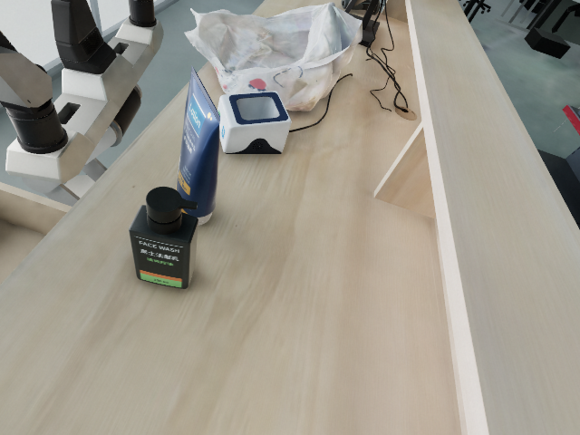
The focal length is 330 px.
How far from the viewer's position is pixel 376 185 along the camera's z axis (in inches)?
24.35

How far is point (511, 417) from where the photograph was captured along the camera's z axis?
208mm

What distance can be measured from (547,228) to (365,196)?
0.28 m

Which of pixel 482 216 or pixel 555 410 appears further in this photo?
pixel 482 216

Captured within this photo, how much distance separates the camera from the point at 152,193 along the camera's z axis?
0.30 meters

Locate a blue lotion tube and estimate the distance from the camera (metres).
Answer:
(203, 179), 0.370 metres

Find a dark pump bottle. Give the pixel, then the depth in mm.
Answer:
[156,237], 311 mm

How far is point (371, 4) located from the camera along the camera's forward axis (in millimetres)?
1055

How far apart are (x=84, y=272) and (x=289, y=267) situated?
251 mm

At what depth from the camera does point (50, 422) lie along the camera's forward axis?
0.28 meters

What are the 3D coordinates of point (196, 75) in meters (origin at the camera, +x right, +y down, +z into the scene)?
(-0.097, -0.147, 0.334)

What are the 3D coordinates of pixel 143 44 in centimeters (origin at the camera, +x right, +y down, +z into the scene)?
(-49.8, -58.6, 108.8)

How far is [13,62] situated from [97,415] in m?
0.55

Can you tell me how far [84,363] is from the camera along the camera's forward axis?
1.026ft

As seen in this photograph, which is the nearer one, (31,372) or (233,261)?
(31,372)

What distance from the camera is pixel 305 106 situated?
27.54 inches

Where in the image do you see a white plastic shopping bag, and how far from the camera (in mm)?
(248, 55), 811 mm

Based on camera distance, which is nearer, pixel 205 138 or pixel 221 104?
pixel 205 138

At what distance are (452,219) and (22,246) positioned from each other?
1.995 feet

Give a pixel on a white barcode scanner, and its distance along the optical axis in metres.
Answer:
(240,120), 0.537 metres

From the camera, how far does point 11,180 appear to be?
153.0cm
